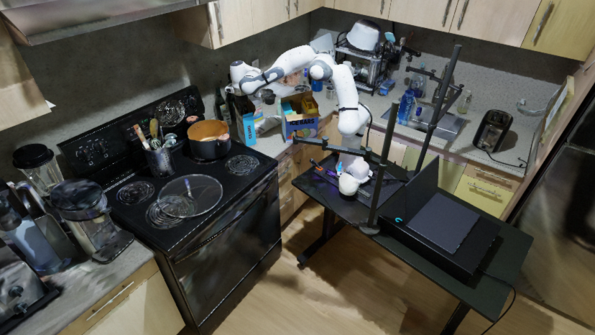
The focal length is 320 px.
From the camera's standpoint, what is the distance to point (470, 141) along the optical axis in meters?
2.11

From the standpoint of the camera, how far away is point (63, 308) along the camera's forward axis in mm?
1244

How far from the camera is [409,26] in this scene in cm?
237.2

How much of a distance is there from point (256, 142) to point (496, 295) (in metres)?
1.49

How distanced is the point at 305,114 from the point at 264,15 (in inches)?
24.10

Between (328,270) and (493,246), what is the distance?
44.94 inches

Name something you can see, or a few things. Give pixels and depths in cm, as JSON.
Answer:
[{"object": "toaster", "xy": [501, 125], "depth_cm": 190.5}, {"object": "glass pan lid", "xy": [197, 201], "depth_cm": 155.2}, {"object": "oven door", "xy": [255, 214], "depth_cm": 187.0}]

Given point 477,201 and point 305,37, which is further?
point 305,37

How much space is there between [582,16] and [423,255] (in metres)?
1.45

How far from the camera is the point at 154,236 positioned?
56.86 inches

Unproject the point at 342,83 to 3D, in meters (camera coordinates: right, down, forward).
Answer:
(0.226, -0.417, 1.600)

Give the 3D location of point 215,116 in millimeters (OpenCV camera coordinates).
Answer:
(-563, -352, 2299)

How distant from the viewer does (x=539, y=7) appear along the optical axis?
1663 mm

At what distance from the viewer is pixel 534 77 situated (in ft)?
6.81

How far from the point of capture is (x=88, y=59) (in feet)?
4.95

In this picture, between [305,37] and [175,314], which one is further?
[305,37]

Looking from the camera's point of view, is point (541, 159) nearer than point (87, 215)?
No

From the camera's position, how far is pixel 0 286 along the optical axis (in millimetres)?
1125
